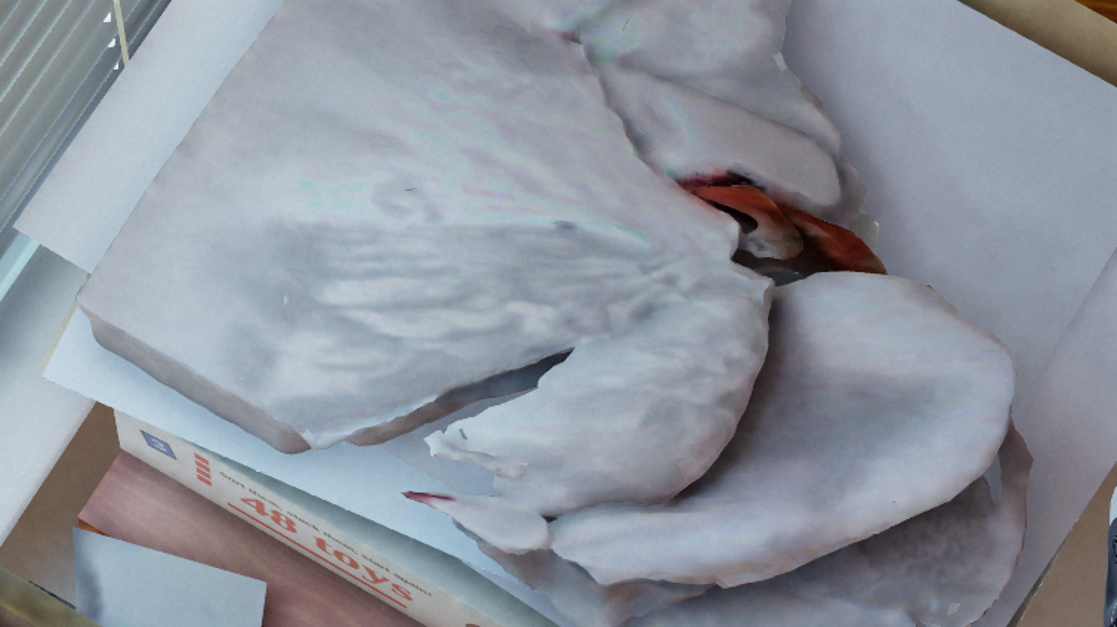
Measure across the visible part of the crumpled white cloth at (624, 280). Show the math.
Real size ≈ 26.7 cm
Edge pixels: (244, 53), (1026, 520)
Size in the image = sqrt((1026 - 244)^2 + (520 - 53)^2) = 911 px
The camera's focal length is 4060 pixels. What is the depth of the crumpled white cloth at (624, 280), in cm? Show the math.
Depth = focal length * real size / size in the image = 4060 * 26.7 / 911 = 119.0 cm
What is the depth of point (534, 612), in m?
1.202
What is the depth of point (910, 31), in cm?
124.4
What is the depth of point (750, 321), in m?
1.162
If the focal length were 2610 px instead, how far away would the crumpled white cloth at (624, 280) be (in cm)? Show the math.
Depth = focal length * real size / size in the image = 2610 * 26.7 / 911 = 76.5 cm
